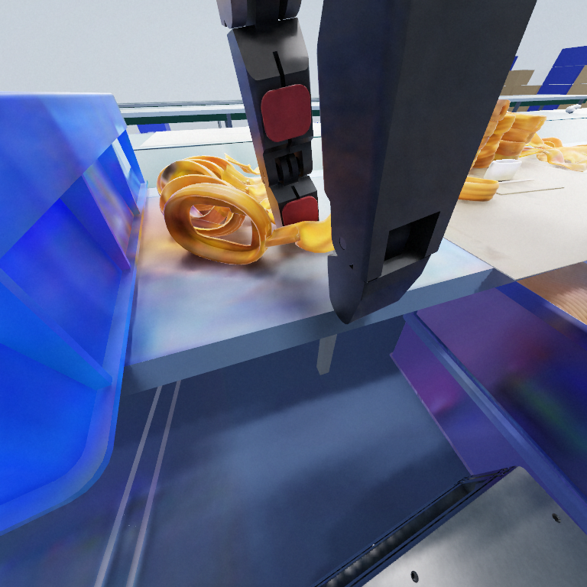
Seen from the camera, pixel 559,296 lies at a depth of 49.5 cm.
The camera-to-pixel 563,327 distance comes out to 37.2 cm.
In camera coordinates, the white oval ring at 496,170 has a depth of 33.8 cm.
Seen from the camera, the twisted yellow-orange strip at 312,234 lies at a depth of 19.7 cm.
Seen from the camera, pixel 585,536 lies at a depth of 30.4 cm.
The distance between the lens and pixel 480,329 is 53.5 cm.
